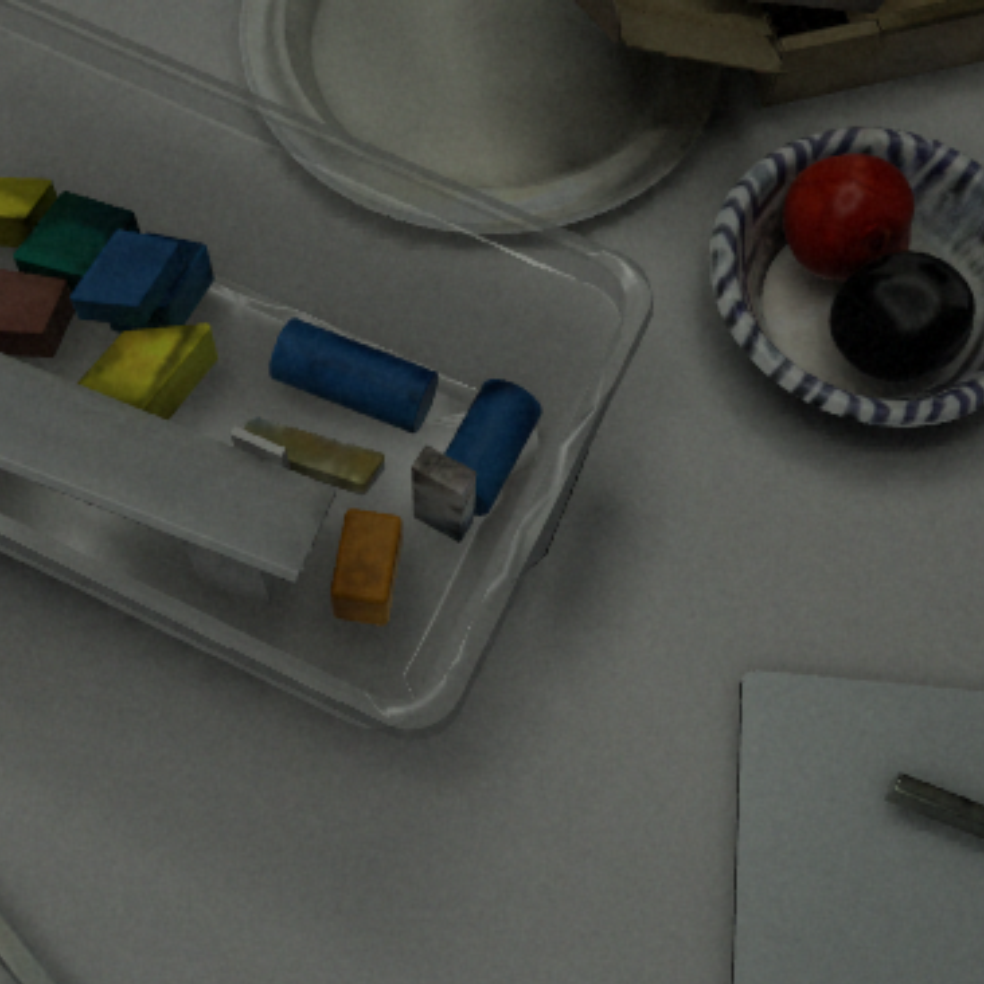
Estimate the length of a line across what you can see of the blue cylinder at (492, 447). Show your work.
True size ≈ 2.8 cm
Edge pixels: (457, 429), (516, 460)
Size in the image = √((516 - 457)² + (460 - 429)²) = 67 px
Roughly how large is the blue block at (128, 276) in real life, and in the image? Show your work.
True size ≈ 4.4 cm
Edge pixels: (99, 322), (155, 236)
Size in the image = √((155 - 99)² + (322 - 236)²) = 103 px
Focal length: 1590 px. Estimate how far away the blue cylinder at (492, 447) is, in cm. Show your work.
Depth = focal length × true size / size in the image = 1590 × 2.8 / 67 = 66.4 cm
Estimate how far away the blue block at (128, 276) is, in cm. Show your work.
Depth = focal length × true size / size in the image = 1590 × 4.4 / 103 = 67.9 cm
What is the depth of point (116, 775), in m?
0.65
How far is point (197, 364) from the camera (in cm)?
69.8
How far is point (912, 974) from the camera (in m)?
0.62
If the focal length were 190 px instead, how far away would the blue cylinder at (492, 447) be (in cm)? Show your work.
Depth = focal length × true size / size in the image = 190 × 2.8 / 67 = 7.9 cm
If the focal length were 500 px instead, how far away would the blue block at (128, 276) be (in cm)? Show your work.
Depth = focal length × true size / size in the image = 500 × 4.4 / 103 = 21.4 cm
